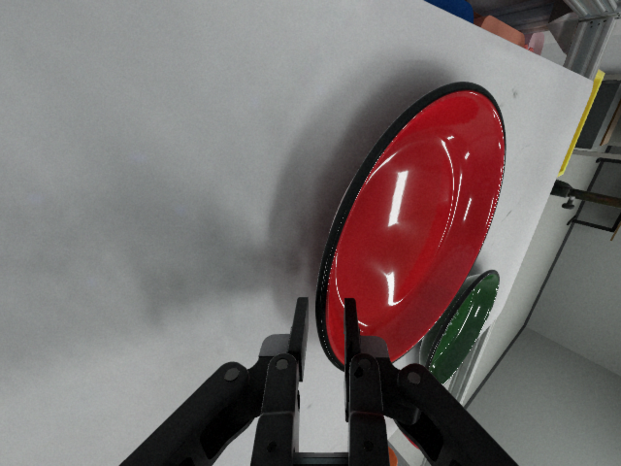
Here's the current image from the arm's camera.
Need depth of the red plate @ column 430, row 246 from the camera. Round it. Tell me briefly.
Close to 27 cm.

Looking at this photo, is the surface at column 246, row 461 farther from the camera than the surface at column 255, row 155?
Yes

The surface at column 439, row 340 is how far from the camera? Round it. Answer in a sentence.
That's 33 cm.

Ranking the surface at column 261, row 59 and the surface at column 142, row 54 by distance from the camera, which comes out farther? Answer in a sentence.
The surface at column 261, row 59 is farther.

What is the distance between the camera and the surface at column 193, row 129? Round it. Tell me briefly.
Roughly 11 cm from the viewpoint.

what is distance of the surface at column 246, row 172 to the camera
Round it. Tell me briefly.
Approximately 13 cm.

